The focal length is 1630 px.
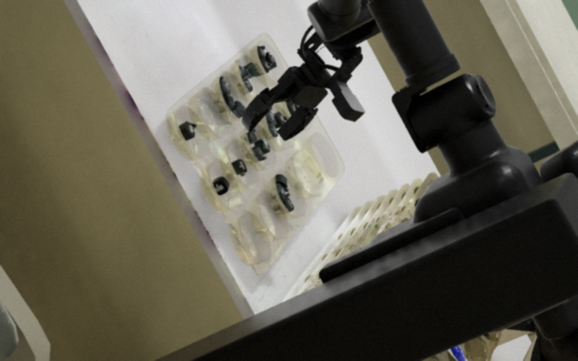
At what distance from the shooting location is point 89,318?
406.2cm

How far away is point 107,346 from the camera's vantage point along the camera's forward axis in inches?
160.54

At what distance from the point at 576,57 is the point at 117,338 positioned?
4.712ft

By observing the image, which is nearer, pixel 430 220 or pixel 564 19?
pixel 430 220

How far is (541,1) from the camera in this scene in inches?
130.71

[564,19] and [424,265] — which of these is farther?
[564,19]

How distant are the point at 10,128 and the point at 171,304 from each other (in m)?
0.676

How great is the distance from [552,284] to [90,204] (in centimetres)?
209.2

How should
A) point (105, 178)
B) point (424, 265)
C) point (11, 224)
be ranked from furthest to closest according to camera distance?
point (105, 178) → point (11, 224) → point (424, 265)

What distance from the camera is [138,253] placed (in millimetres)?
4384

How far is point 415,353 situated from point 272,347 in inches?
9.24

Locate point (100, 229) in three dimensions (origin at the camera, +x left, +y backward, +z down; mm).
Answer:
(494, -4273, 129)

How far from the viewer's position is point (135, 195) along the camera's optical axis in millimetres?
4495

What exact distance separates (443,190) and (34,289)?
1.572 meters

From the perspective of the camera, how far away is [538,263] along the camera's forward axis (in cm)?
239.8

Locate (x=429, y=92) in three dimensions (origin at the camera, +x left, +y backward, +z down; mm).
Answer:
(-230, -2673, -145)

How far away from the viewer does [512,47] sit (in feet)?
10.482

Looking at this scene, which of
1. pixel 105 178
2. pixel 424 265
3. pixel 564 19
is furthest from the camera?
pixel 105 178

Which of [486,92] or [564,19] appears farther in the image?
[564,19]

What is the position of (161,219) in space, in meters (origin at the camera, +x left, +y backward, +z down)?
(0.356, -4.556, 0.110)

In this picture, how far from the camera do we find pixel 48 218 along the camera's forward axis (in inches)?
161.16

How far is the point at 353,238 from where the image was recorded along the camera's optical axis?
329.9 centimetres

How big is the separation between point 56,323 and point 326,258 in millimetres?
969
